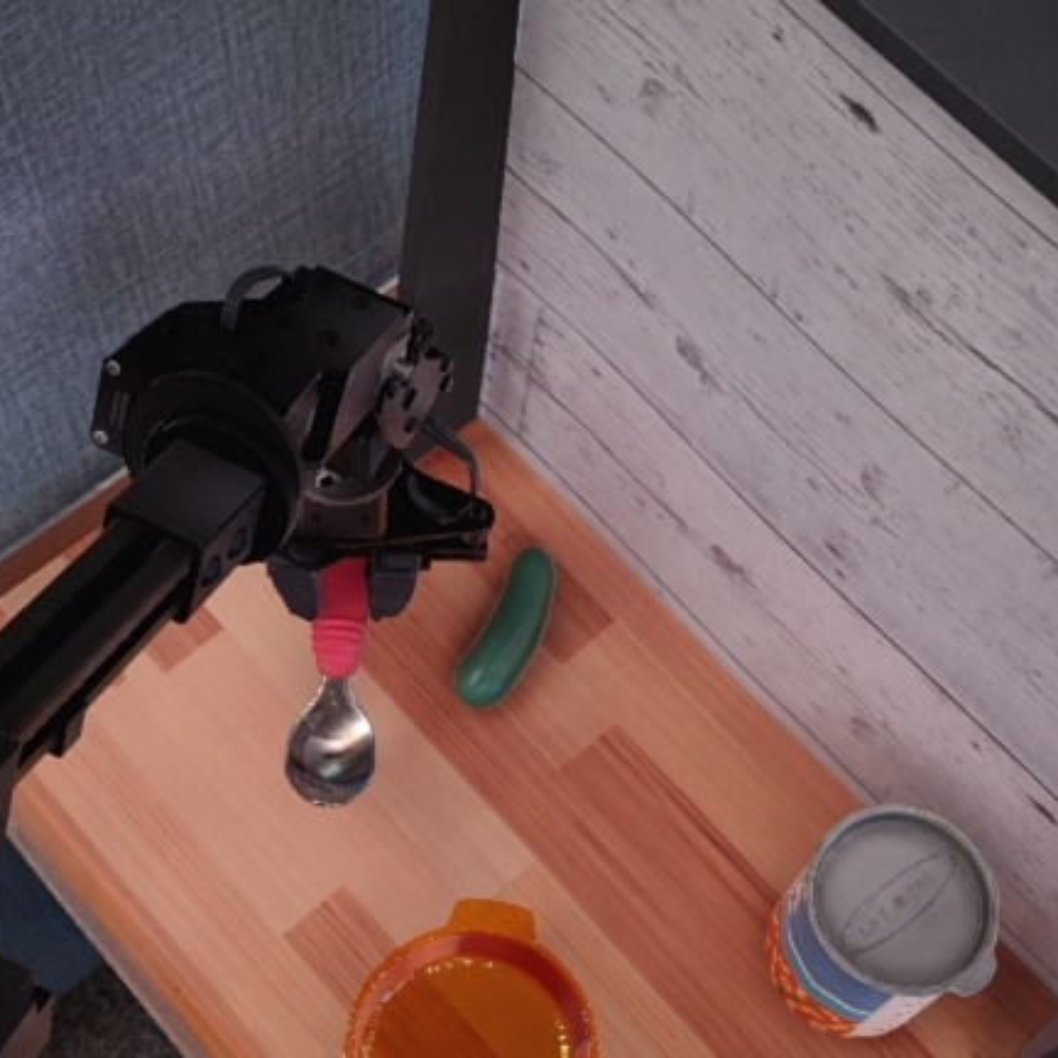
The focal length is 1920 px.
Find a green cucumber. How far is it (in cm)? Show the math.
Pixel: (517, 615)
Edge pixels: (471, 707), (550, 556)
Span in pixels = √((550 - 471)² + (707 - 556)²) = 170 px
True span ≈ 6.9 cm
Distance = focal length × true span / span in pixels = 1920 × 6.9 / 170 = 77.9 cm
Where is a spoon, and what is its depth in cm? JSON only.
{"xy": [324, 733], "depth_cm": 67.8}
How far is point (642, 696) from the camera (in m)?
0.75
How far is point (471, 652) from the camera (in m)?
0.73
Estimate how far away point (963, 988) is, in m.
0.62
